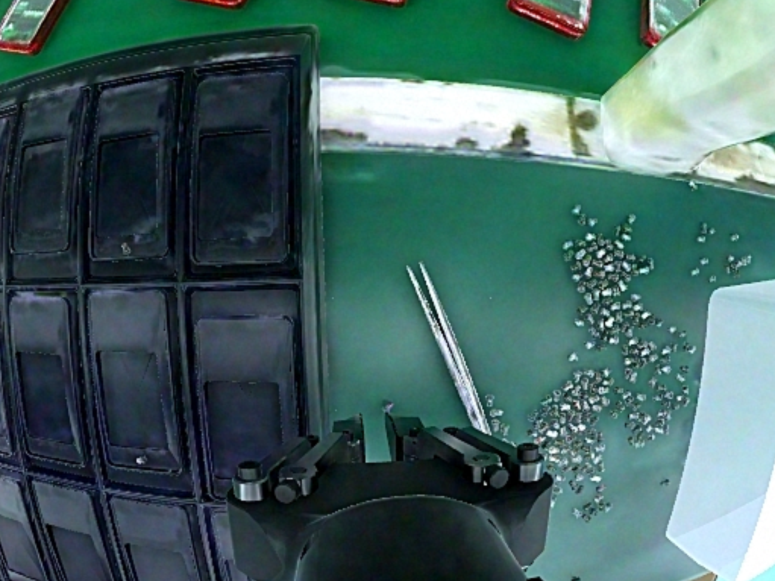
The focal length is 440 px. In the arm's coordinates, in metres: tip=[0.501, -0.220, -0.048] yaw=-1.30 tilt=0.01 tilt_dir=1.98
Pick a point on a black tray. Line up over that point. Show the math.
Black tray: pixel (296, 299)
Spot straight below the gripper: (372, 412)
Gap right in the image ≈ -0.039 m
Gap up in the image ≈ 0.065 m
Image right, in the arm's axes = (cos(yaw), sin(yaw)) = (cos(-1.30), sin(-1.30)) = (0.267, -0.964)
Image up, in the arm's axes = (-sin(yaw), cos(yaw)) = (0.964, 0.267)
Move = gap right × image right + gap up × image up = -0.039 × (0.267, -0.964) + 0.065 × (0.964, 0.267) = (0.052, 0.055) m
New position = tip + move = (0.501, -0.220) + (0.052, 0.055) = (0.553, -0.165) m
Length of the move = √(0.052² + 0.055²) = 0.076 m
Already lined up (within 0.02 m)? 0.076 ≥ 0.02, so no
